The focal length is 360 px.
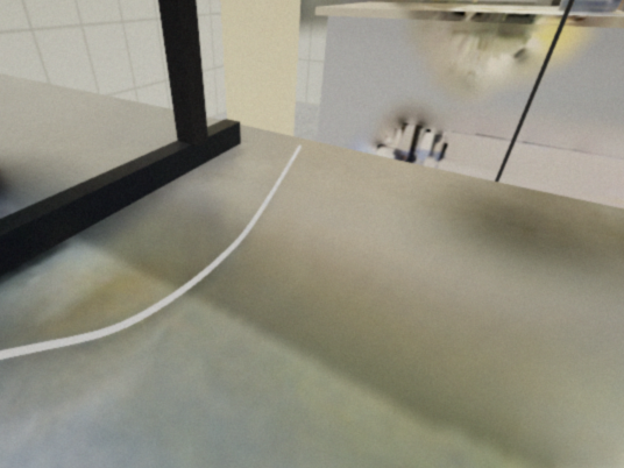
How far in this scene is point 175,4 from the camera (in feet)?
1.030

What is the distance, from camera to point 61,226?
26.8cm

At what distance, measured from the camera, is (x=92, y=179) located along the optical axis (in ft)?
0.997

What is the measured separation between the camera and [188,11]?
325 mm

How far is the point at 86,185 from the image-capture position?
11.58 inches

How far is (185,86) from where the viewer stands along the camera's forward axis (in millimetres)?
354

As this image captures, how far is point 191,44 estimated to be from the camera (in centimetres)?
34.1

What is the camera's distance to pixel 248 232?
311 mm
